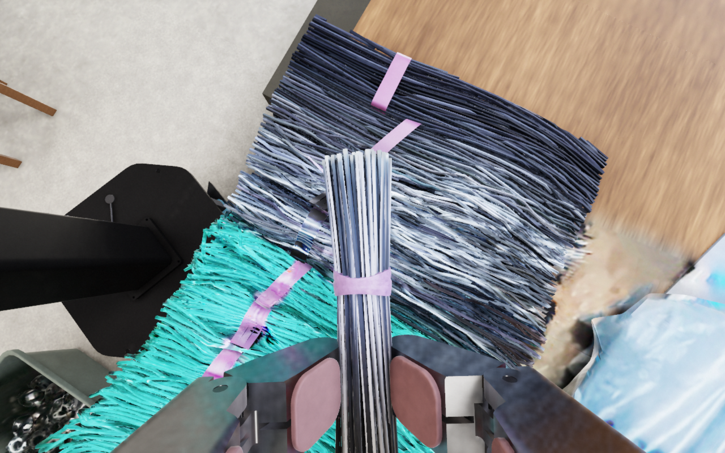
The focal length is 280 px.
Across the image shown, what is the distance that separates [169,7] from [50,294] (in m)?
1.282

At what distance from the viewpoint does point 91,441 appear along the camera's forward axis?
0.696 ft

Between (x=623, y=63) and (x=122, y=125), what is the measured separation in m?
1.551

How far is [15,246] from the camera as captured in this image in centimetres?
46.6

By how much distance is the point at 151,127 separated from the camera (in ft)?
3.796

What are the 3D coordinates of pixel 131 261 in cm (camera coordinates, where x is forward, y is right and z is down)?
(67.7, -55.9, 8.4)

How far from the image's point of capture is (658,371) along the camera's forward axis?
20.7 cm

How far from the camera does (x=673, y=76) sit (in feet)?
0.921

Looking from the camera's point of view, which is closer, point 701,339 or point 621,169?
point 701,339

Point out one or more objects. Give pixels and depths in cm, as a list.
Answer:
- wooden stool (46, 109): 113.1 cm

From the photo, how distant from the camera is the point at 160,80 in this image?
1178mm

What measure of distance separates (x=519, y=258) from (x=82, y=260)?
0.765 metres

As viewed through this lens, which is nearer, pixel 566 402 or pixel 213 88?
pixel 566 402

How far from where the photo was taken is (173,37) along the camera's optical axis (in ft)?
3.932

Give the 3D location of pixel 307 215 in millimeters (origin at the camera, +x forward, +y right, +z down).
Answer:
(224, -44, -9)

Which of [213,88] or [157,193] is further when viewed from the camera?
[213,88]

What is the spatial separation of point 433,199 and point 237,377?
0.597ft

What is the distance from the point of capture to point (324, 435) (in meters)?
0.212
